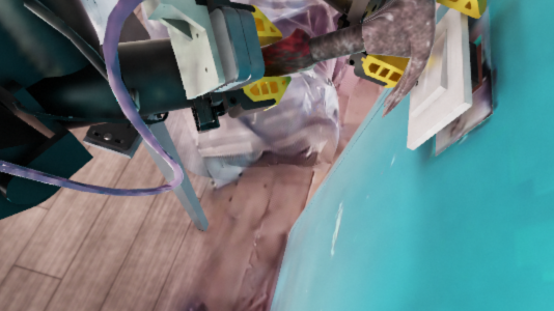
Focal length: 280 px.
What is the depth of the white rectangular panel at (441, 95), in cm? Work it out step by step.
True size ≈ 8.9 cm
Edge pixels: (424, 141), (467, 28)
Size in pixels = √((467 − 424)² + (141 − 28)²) = 121 px
Distance = focal length × true size / size in pixels = 280 × 8.9 / 121 = 20.6 cm
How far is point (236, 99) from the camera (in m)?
0.238
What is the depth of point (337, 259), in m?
0.448
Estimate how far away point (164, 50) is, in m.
0.217
